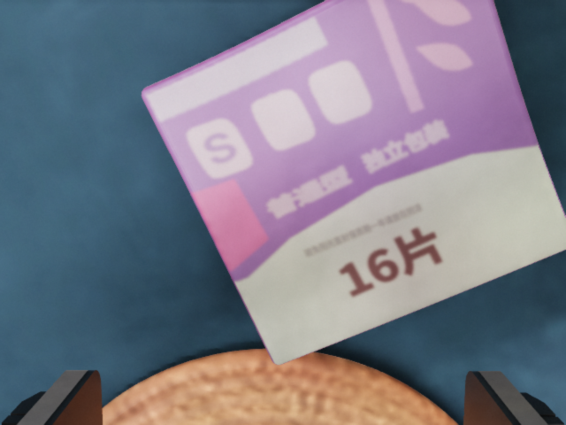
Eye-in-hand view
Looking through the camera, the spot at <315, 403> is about 17.5 cm away.
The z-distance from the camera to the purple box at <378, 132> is 11.7 cm.
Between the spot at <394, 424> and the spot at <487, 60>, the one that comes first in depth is the spot at <487, 60>.
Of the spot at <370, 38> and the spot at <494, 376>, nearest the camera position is the spot at <370, 38>.
